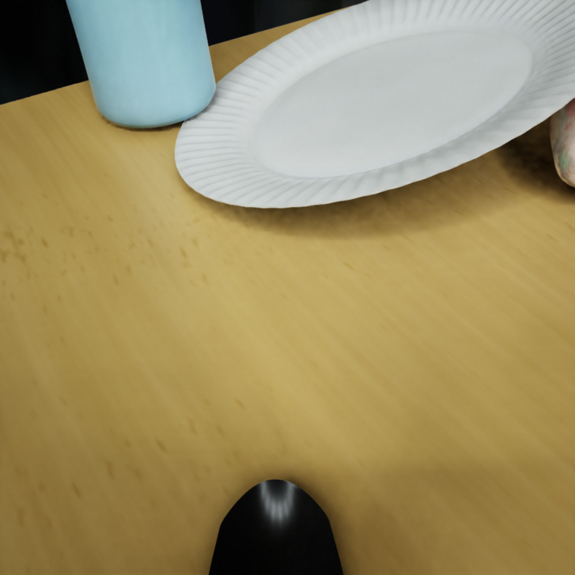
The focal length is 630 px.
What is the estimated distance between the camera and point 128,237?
0.964ft

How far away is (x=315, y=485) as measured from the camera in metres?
0.202

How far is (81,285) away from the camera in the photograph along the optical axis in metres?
0.272

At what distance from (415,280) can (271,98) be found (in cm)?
16.9

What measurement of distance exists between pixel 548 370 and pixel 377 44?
24.2 centimetres

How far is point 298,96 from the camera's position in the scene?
14.57 inches

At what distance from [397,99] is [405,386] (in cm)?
16.3

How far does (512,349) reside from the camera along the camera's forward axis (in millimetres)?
241

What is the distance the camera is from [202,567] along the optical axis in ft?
0.607

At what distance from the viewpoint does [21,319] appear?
258mm

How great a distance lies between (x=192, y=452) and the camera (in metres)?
0.212

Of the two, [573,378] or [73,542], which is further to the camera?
[573,378]

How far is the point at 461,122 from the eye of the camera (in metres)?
0.284

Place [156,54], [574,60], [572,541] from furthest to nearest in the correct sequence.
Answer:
[156,54] > [574,60] > [572,541]

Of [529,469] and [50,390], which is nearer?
[529,469]

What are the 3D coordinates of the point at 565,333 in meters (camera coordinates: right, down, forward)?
(0.108, 0.018, 0.246)

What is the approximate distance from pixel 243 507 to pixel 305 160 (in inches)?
7.05

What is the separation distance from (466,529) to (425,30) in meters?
0.295

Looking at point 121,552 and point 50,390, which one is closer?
point 121,552

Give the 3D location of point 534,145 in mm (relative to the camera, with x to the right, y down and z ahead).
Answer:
(134, -77, 342)

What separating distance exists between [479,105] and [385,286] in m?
0.097

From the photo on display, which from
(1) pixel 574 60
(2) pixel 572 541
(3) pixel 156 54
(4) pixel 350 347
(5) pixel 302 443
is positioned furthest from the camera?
(3) pixel 156 54

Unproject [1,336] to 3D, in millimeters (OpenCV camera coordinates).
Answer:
(-114, 19, 252)
